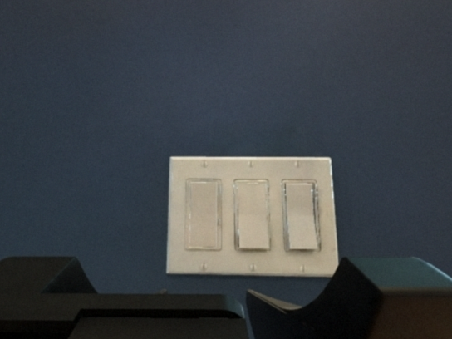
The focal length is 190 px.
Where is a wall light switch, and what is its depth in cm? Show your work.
Location: (299, 169)
Endpoints: (167, 216), (334, 216)
Apparent size = 334 - 167 = 167 px
Physical size ~ 15.9 cm
Distance from the camera = focal length * physical size / apparent size = 190 * 15.9 / 167 = 18.1 cm
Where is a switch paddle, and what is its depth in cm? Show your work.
Location: (202, 219)
Endpoints: (203, 182), (203, 247)
Apparent size = 247 - 182 = 65 px
Physical size ~ 6.1 cm
Distance from the camera = focal length * physical size / apparent size = 190 * 6.1 / 65 = 17.8 cm
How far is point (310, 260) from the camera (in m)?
0.177
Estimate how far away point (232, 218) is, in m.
0.184
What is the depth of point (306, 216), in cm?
18.0
